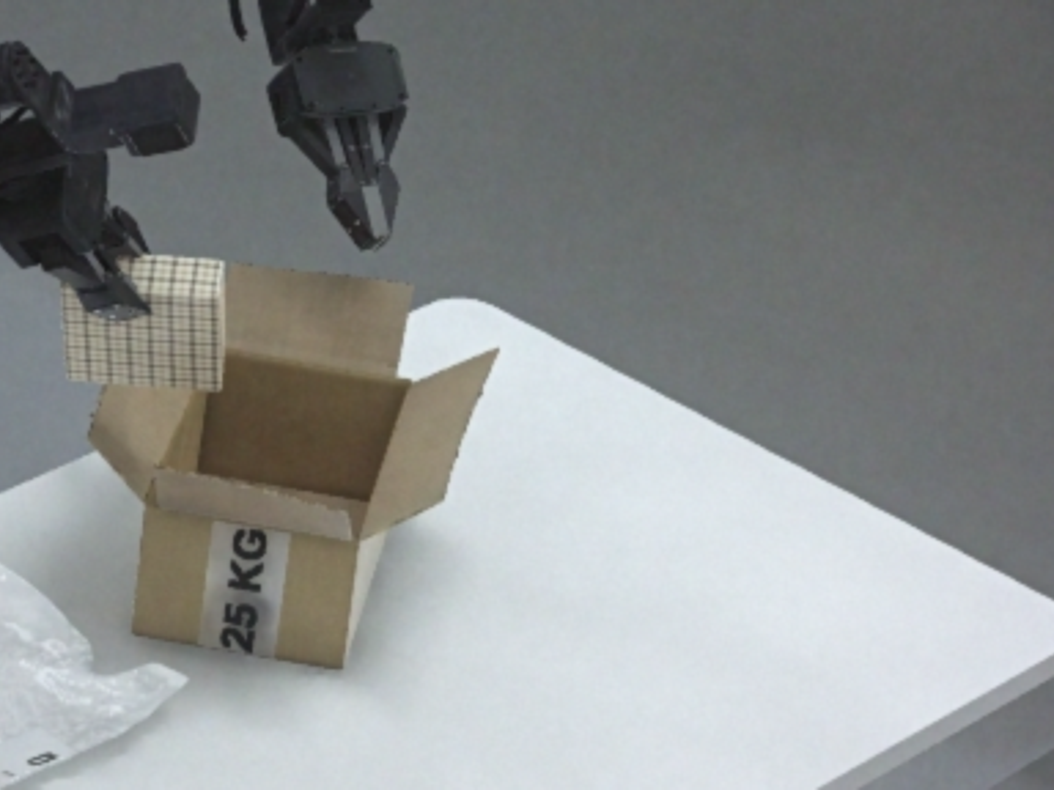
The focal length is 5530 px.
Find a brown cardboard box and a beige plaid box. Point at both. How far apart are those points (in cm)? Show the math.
Brown cardboard box: at (248, 541), depth ~ 360.0 cm
Beige plaid box: at (119, 352), depth ~ 354.0 cm
Offset in the image plane ~ 14.7 cm
Depth offset = 360.0 - 354.0 = 6.0 cm
Total distance = sqrt(offset in the image plane**2 + depth offset**2) = sqrt(14.7**2 + 6.0**2) = 15.9 cm
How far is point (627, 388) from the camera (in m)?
4.013
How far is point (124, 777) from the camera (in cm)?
351.1
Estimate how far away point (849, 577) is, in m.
3.815
